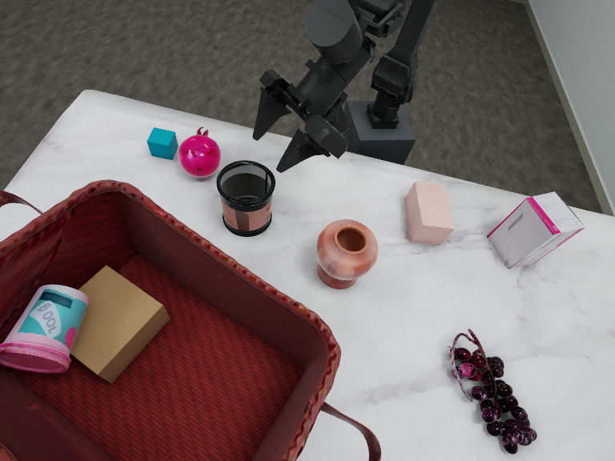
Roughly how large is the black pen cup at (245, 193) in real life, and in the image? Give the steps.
Actual size: about 13.2 cm
Opposite edges: (245, 160), (245, 236)
Size in the image = 236 - 160 = 76 px
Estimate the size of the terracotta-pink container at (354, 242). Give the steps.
Actual size: about 9.1 cm
Opposite edges: (317, 254), (377, 254)
Size in the image = 377 - 317 = 60 px
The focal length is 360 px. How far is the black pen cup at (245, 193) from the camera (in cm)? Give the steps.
Depth = focal length * actual size / size in the image = 360 * 13.2 / 76 = 62.5 cm
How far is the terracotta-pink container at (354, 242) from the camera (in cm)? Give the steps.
Depth = focal length * actual size / size in the image = 360 * 9.1 / 60 = 54.6 cm
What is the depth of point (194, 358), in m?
0.502
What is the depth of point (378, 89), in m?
0.785
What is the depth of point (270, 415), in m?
0.474
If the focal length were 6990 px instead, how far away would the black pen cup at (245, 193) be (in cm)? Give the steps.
Depth = focal length * actual size / size in the image = 6990 * 13.2 / 76 = 1214.1 cm
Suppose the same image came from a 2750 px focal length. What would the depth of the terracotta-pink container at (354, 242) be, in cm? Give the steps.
Depth = focal length * actual size / size in the image = 2750 * 9.1 / 60 = 417.1 cm
